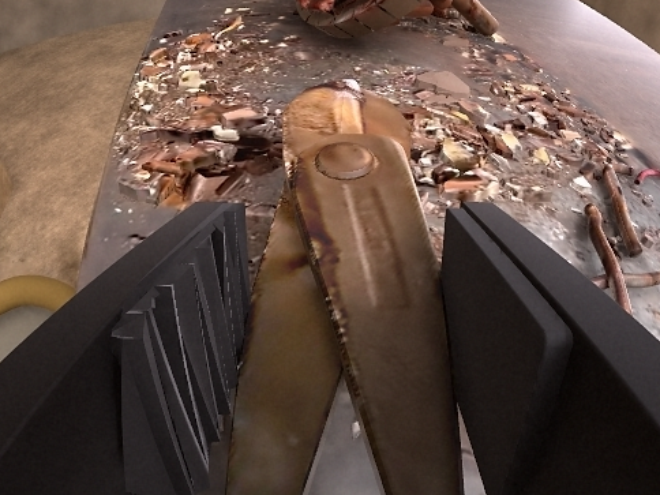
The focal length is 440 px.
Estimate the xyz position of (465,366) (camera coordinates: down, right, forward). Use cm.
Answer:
(1.8, 2.0, 6.2)

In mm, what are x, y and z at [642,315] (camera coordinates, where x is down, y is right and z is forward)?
(24, 116, 131)

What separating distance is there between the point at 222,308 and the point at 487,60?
0.274m

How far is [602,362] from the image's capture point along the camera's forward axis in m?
0.030

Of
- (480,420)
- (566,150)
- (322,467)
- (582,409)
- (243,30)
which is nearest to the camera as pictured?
(582,409)

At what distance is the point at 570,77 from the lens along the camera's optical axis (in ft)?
0.896

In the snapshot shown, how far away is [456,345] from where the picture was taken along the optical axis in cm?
6.8

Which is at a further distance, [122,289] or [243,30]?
[243,30]

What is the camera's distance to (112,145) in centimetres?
17.7

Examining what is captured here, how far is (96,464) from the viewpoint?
0.032 metres

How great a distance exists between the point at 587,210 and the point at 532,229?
0.031 meters

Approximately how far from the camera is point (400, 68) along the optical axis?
24.1cm

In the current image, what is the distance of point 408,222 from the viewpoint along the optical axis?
9.0 centimetres

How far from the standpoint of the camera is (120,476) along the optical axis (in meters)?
0.035

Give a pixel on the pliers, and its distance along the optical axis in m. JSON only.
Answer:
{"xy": [340, 222], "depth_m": 0.090}

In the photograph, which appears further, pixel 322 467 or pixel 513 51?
pixel 513 51

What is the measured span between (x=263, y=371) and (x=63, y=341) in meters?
0.043
